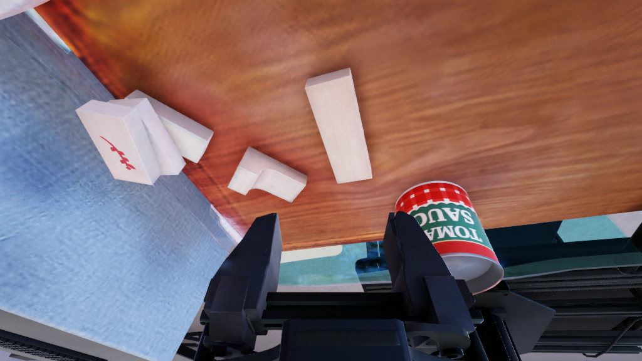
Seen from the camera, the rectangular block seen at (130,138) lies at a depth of 16.7 centimeters.
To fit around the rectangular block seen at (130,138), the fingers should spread 3.7 centimeters.
